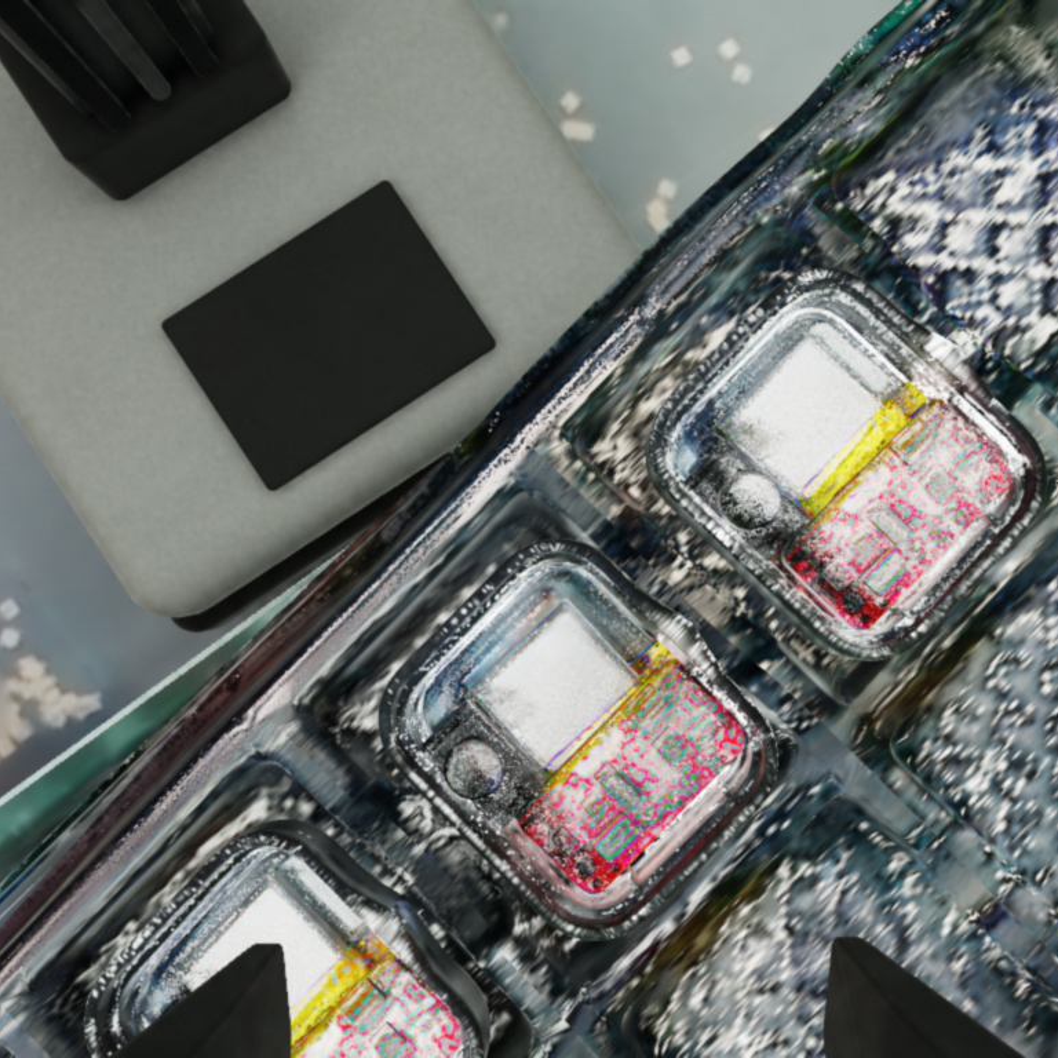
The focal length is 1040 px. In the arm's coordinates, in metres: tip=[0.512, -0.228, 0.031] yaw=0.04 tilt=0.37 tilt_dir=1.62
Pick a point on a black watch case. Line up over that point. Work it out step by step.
Black watch case: at (845, 506)
Spot straight below the gripper: (557, 925)
Error right in the picture ~ 0.038 m
Error up in the picture ~ 0.053 m
Picture right, in the arm's axes = (cos(yaw), sin(yaw)) = (cos(0.04), sin(0.04)) = (0.999, 0.040)
Picture up, in the arm's axes = (-sin(yaw), cos(yaw)) = (-0.040, 0.999)
Move = error right * picture right + error up * picture up = 0.038 * (0.999, 0.040) + 0.053 * (-0.040, 0.999) = (0.036, 0.054) m
Goal = tip + move = (0.512, -0.228) + (0.036, 0.054) = (0.548, -0.174) m
Length of the move = sqrt(0.036**2 + 0.054**2) = 0.065 m
Lined up to begin with (within 0.02 m)? 0.065 >= 0.02, so no
